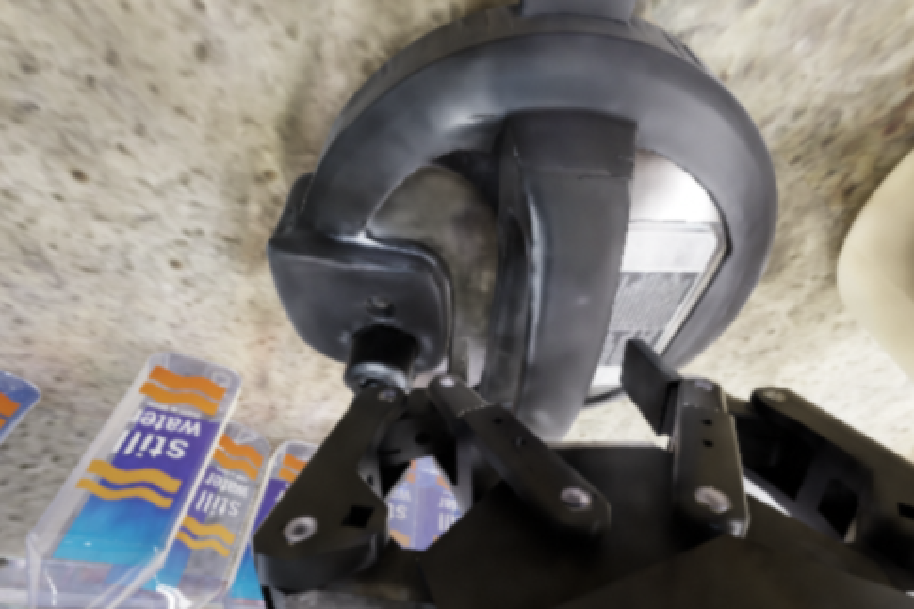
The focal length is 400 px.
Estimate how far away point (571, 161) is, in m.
0.117
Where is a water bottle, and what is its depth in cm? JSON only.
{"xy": [87, 523], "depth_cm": 20.5}
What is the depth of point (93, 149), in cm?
17.8
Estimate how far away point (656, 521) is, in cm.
7.5
